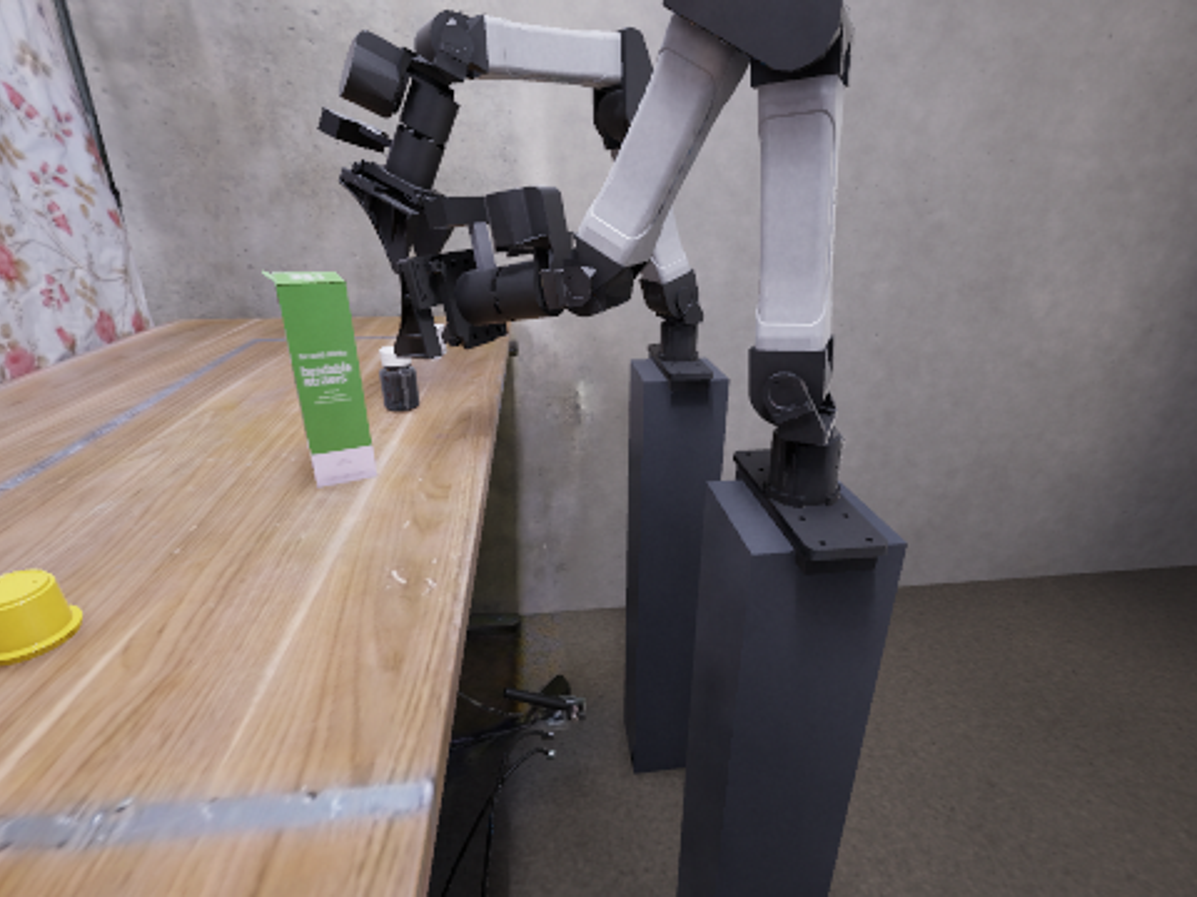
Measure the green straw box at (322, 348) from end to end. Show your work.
Physical size: about 20.6 cm
Edge pixels: (302, 271), (356, 480)
Size in the image = sqrt((356 - 302)^2 + (480 - 271)^2) = 216 px
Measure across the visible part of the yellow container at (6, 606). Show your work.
Physical size: about 6.0 cm
Edge pixels: (7, 573), (32, 660)
Size in the image = sqrt((32 - 7)^2 + (660 - 573)^2) = 91 px
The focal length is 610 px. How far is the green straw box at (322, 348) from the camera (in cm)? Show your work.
Distance = focal length * physical size / size in the image = 610 * 20.6 / 216 = 58.2 cm
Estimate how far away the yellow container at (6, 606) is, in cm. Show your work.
Distance = focal length * physical size / size in the image = 610 * 6.0 / 91 = 40.2 cm
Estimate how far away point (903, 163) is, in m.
1.450
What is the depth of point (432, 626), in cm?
41.9
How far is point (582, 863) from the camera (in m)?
1.132
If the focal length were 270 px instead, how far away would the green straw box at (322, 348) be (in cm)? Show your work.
Distance = focal length * physical size / size in the image = 270 * 20.6 / 216 = 25.8 cm
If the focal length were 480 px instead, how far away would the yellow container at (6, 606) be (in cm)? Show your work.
Distance = focal length * physical size / size in the image = 480 * 6.0 / 91 = 31.6 cm
